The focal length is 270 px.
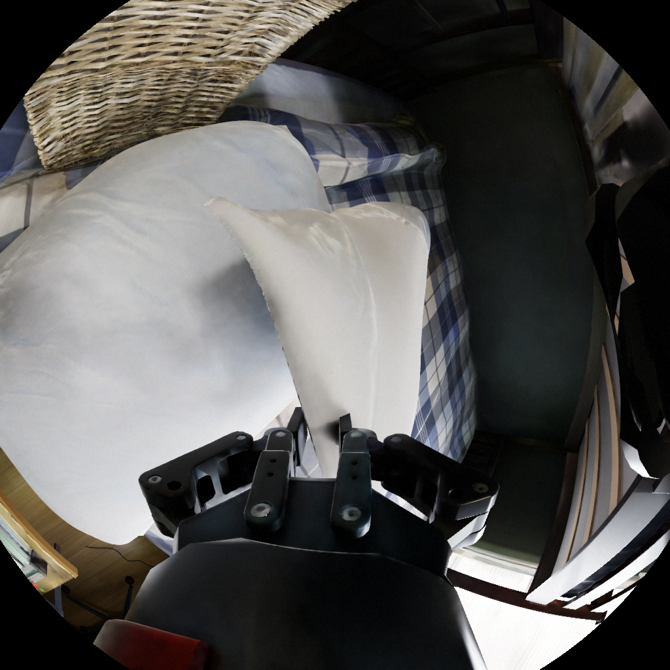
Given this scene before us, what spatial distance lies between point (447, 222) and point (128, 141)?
1.153 metres

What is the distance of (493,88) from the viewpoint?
0.699m

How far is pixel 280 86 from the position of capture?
19.38 inches

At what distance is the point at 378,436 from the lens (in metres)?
0.194

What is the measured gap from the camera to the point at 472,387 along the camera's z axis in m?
1.315

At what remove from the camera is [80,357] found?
184mm

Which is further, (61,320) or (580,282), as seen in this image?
(580,282)

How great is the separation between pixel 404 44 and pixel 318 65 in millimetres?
841

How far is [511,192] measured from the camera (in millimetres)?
929

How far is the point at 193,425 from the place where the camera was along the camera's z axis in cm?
28.3

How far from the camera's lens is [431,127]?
1001mm

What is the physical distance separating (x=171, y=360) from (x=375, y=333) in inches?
8.60

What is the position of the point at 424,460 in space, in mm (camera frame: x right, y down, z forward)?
(36, 50, 96)

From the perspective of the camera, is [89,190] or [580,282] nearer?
[89,190]

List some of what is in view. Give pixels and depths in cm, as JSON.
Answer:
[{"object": "white pillow", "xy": [341, 354], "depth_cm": 14.4}]

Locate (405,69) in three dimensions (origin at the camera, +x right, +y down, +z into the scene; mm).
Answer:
(269, -1017, 650)

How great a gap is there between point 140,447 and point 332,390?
0.261 metres

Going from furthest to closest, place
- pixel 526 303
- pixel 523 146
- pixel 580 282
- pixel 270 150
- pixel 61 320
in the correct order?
1. pixel 526 303
2. pixel 580 282
3. pixel 523 146
4. pixel 270 150
5. pixel 61 320
